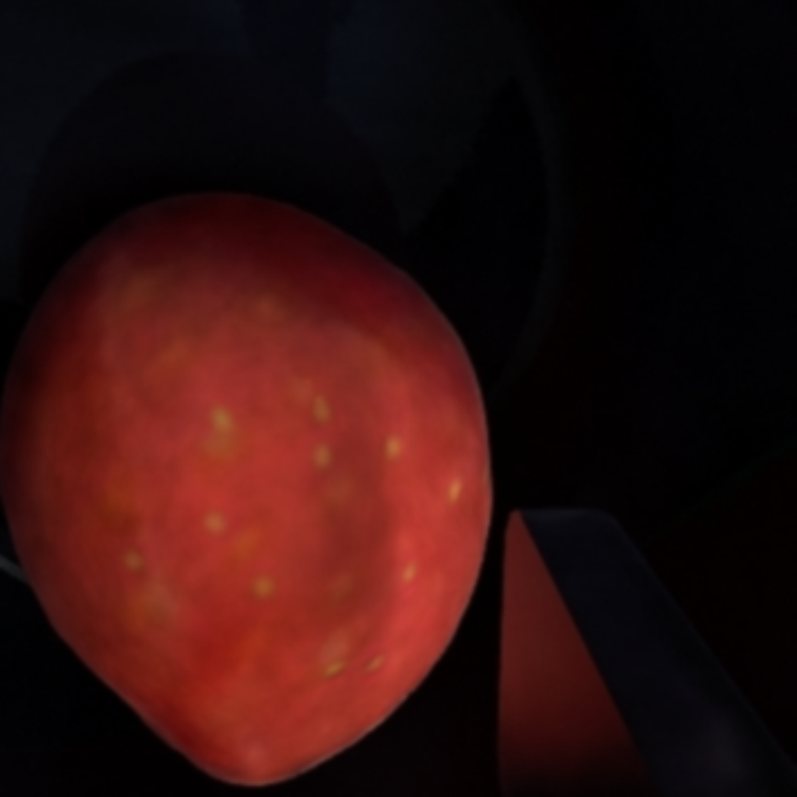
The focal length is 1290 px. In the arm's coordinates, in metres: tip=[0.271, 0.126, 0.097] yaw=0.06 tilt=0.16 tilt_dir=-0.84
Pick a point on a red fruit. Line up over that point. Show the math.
Red fruit: at (213, 369)
Where the gripper would land: (163, 519)
Offset right in the image ≈ 0.005 m
Offset up in the image ≈ 0.010 m
Image right, in the arm's axes = (cos(yaw), sin(yaw)) = (cos(0.06), sin(0.06)) = (0.998, 0.060)
Image up, in the arm's axes = (-sin(yaw), cos(yaw)) = (-0.060, 0.998)
Move = offset right × image right + offset up × image up = 0.005 × (0.998, 0.060) + 0.010 × (-0.060, 0.998) = (0.004, 0.010) m
New position = tip + move = (0.271, 0.126) + (0.004, 0.010) = (0.275, 0.136) m
Distance to move = √(0.004² + 0.010²) = 0.011 m
Lined up before moving (within 0.02 m)? 0.011 < 0.02, so yes
